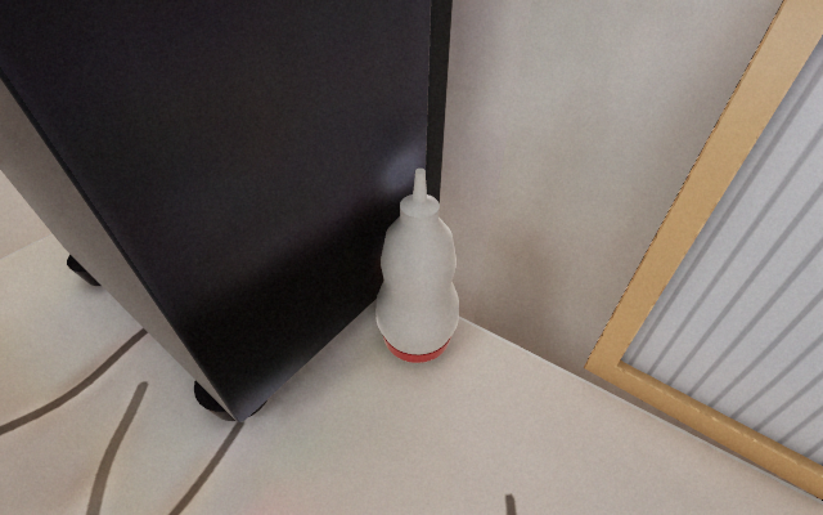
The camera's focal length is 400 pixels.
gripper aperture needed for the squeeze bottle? 46 millimeters
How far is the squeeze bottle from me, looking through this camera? 231 millimeters
